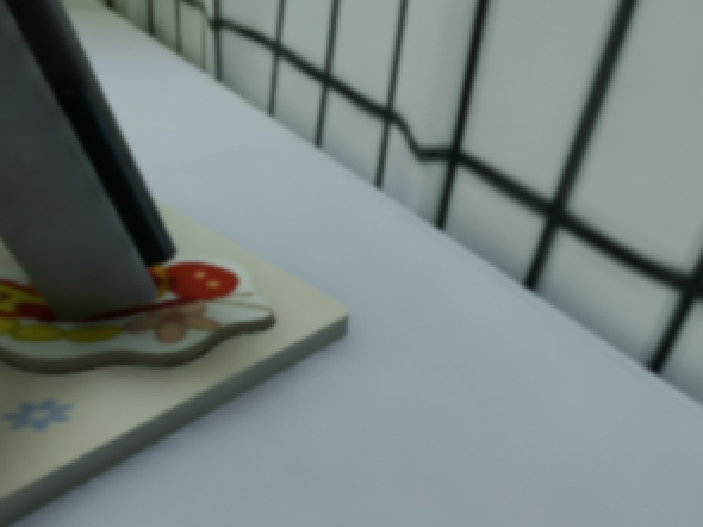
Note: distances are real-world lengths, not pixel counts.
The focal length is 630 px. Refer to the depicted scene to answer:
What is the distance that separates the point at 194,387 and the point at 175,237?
0.073 m

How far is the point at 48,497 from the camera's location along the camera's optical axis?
0.119 m

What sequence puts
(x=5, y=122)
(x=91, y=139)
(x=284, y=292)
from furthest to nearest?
(x=284, y=292)
(x=91, y=139)
(x=5, y=122)

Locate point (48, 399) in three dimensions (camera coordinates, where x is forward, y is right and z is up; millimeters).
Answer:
(135, -61, -28)

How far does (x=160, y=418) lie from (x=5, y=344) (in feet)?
0.126

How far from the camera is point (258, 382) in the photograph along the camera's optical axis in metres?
0.153

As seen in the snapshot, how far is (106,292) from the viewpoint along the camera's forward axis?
5.90 inches

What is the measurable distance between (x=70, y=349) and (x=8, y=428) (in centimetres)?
2.2

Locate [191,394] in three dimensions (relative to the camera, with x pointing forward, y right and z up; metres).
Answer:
(0.139, -0.035, -0.029)

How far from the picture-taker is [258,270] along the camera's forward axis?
0.619ft

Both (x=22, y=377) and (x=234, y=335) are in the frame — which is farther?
(x=234, y=335)

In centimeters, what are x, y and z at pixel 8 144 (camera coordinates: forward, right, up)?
(13.2, -6.5, 2.1)

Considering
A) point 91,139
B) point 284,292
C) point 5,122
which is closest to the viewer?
point 5,122

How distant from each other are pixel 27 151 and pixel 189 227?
0.077 meters

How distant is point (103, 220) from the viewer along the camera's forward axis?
0.141m

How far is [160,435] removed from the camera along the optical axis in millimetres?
135

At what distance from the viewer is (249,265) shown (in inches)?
7.51

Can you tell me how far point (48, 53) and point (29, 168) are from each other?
0.028 metres

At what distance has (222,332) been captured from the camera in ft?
0.518

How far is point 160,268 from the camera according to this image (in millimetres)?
180

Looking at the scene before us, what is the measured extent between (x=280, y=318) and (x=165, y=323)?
0.090 feet

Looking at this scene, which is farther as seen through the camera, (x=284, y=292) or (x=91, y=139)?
(x=284, y=292)
